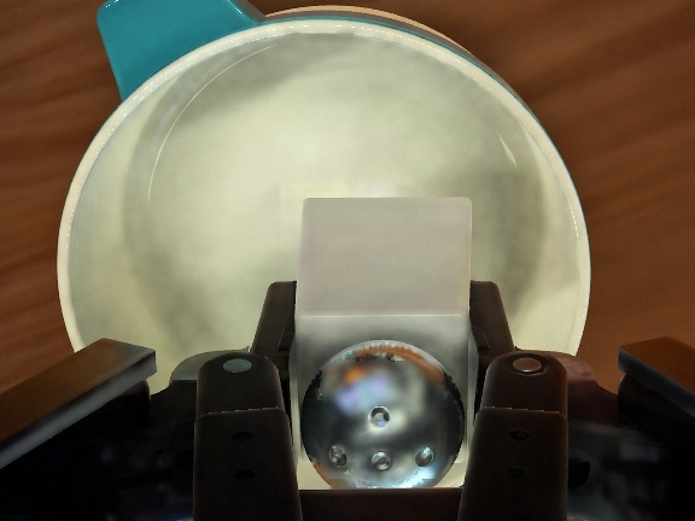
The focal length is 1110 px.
> Depth of the salt cellar at (390, 408) from the viewer, in millimetres?
163 mm
> Of pixel (519, 18) and pixel (281, 339), is the latter farther from the camera? True or false?
false
> From the camera, how far is pixel (615, 484), in millimetres?
158 mm
> Pixel (212, 41) is how far from the camera, in millimetres?
243 mm
